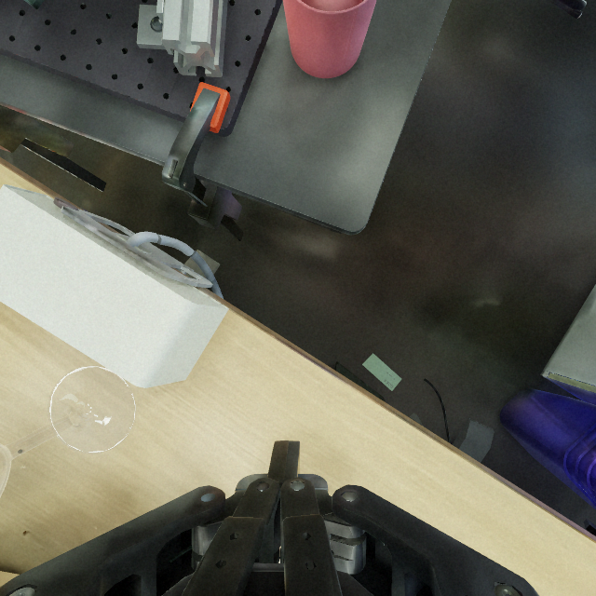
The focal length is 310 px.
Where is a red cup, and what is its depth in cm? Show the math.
Pixel: (324, 45)
Edges: (289, 39), (364, 39)
Apparent span = 364 - 289 = 75 px
Actual span ≈ 6.3 cm
Distance = focal length * actual span / apparent span = 310 * 6.3 / 75 = 26.0 cm
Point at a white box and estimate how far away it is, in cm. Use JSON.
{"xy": [94, 308], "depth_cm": 22.9}
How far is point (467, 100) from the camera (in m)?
1.031
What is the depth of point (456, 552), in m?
0.082
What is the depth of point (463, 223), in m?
1.030
